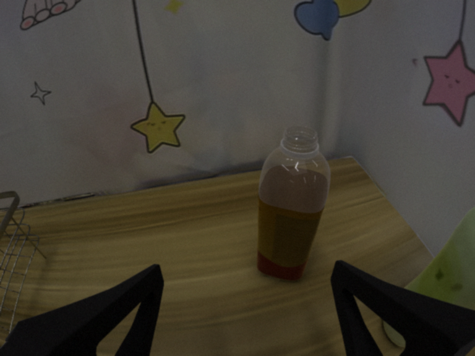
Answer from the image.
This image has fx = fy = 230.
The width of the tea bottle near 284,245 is 5.2 cm.
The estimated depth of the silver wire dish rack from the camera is 17.0 cm.
